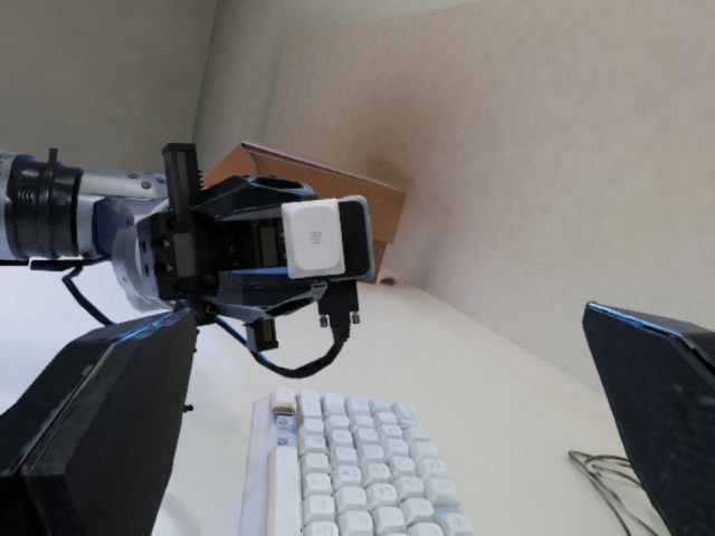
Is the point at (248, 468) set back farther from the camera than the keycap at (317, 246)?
yes
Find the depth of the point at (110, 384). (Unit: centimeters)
around 6.5 centimeters
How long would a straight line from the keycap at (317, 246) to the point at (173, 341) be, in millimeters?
around 64 millimeters
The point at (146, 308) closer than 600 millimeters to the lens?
yes
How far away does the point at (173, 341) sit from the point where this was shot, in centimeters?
around 9.0 centimeters
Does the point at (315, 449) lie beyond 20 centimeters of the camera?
yes
